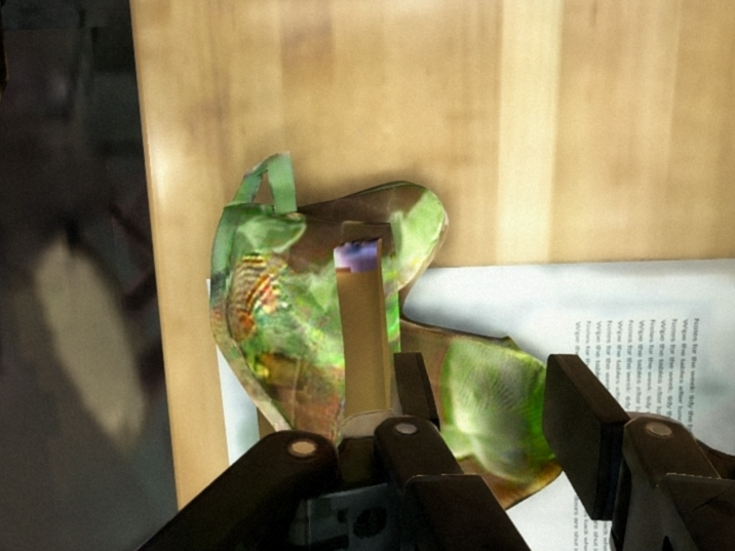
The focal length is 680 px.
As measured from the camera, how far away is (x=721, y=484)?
96 millimetres

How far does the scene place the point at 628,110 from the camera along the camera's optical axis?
316 millimetres

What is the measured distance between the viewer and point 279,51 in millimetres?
326

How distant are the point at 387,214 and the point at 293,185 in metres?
0.05

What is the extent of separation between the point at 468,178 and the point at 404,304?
0.234ft

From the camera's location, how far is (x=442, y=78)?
321mm

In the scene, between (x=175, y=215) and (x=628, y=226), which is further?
(x=175, y=215)

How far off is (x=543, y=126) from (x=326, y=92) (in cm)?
10.5

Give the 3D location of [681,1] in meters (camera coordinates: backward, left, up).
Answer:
(-0.302, -0.140, 0.122)

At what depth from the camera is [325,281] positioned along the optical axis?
30.1 centimetres

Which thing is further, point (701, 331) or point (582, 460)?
point (701, 331)

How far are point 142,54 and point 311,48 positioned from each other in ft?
0.28

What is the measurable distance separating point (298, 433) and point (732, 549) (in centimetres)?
6.6

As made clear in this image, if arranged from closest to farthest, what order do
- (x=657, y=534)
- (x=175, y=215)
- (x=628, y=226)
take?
(x=657, y=534) → (x=628, y=226) → (x=175, y=215)

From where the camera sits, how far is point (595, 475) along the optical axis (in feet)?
0.44

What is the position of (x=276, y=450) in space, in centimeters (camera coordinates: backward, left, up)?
(-11.2, 1.5, -2.9)

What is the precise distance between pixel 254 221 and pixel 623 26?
7.42 inches

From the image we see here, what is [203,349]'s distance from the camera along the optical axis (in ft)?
1.21

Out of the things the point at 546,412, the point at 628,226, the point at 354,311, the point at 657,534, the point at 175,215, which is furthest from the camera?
the point at 175,215

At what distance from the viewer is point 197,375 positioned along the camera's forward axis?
1.228 ft

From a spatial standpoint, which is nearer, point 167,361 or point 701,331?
point 701,331

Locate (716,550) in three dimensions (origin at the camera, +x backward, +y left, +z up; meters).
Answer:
(-0.082, -0.042, -0.033)

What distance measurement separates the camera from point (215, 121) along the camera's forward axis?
338 mm
